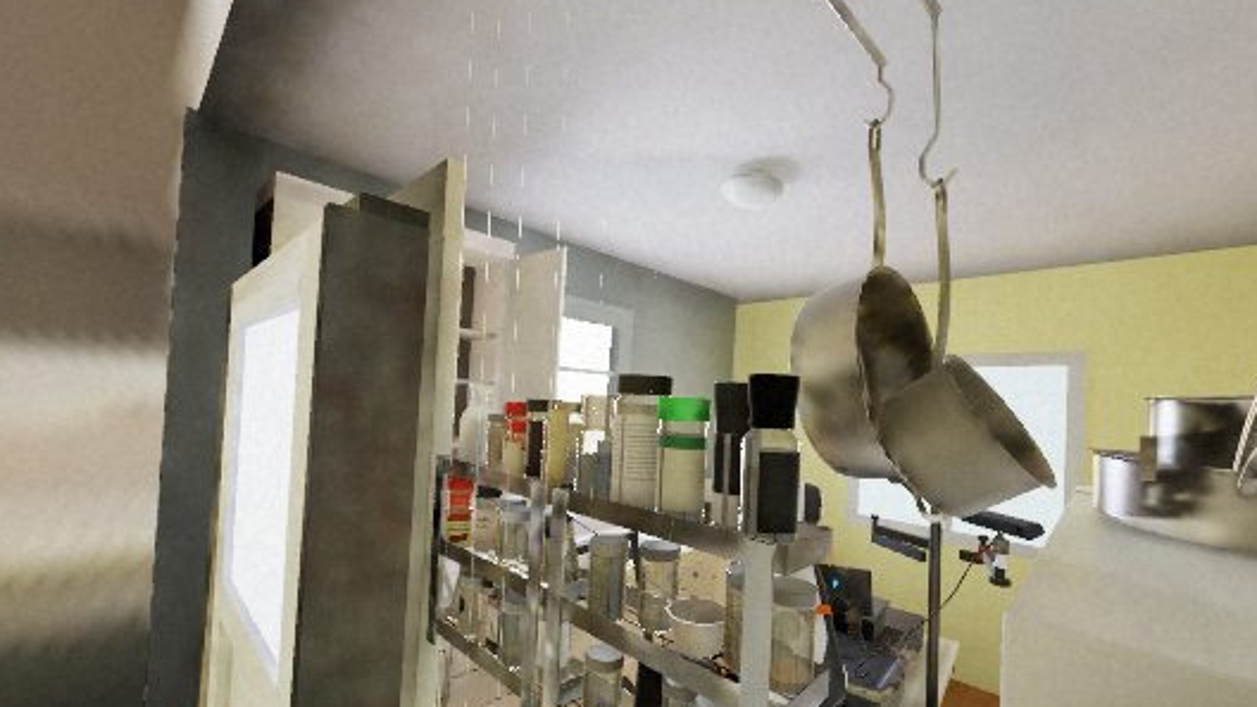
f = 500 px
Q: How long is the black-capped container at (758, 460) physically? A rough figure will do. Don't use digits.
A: five inches
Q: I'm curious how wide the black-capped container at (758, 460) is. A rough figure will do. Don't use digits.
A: two inches
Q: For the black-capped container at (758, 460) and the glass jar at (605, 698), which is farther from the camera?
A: the glass jar
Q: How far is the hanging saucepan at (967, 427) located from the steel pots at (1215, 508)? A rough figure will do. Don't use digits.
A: twelve inches
